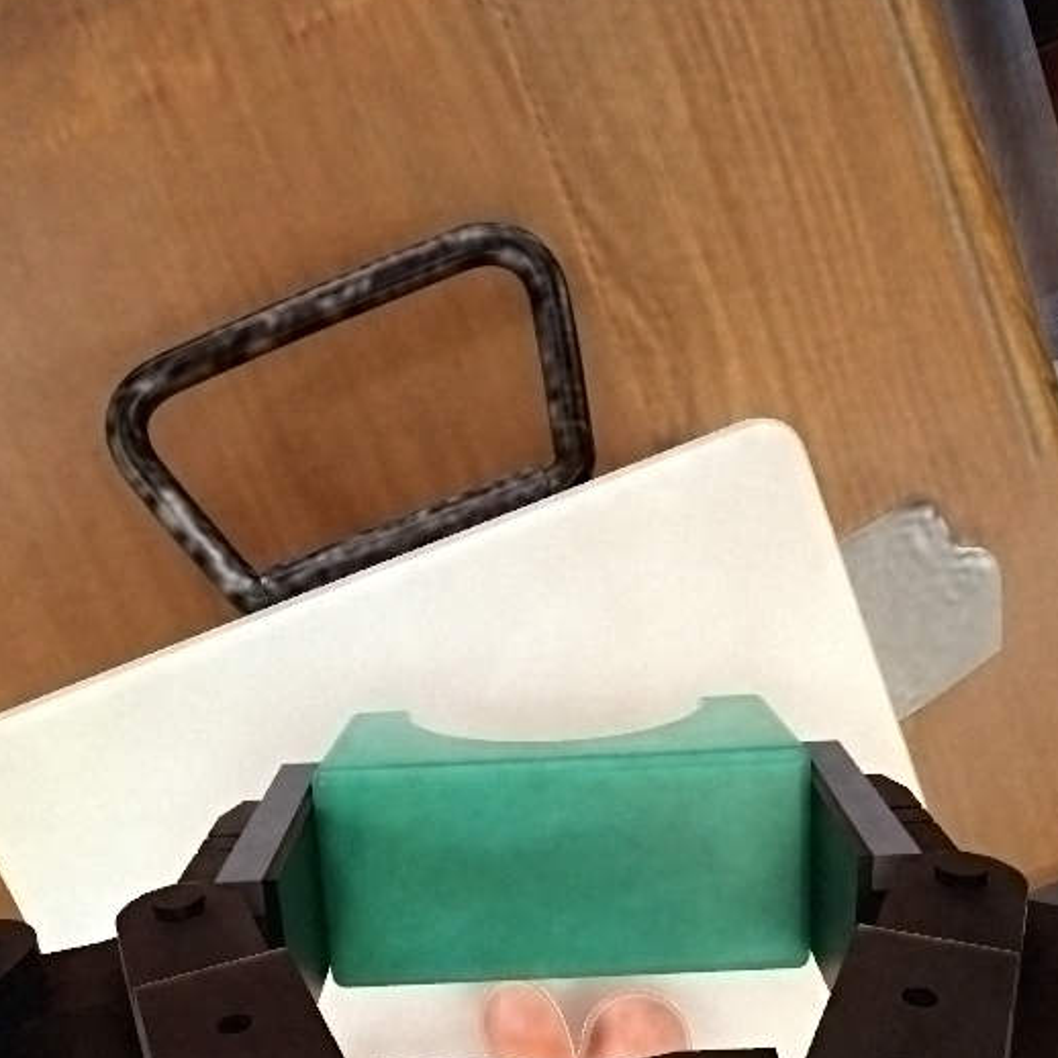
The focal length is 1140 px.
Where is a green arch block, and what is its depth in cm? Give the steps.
Location: (550, 846)
Edges: (318, 850), (810, 829)
Span in pixels = sqrt((810 - 318)^2 + (850 - 829)^2) = 492 px
True span: about 5.9 cm
Depth = focal length * true span / span in pixels = 1140 * 5.9 / 492 = 13.7 cm
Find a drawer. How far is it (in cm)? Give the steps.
Location: (468, 254)
Edges: (145, 505), (577, 331)
Span in pixels = sqrt((577 - 145)^2 + (505 - 331)^2) = 466 px
True span: about 9.5 cm
Depth = focal length * true span / span in pixels = 1140 * 9.5 / 466 = 23.2 cm
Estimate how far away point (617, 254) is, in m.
0.266
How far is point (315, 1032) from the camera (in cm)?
8.1
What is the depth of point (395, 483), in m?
0.277
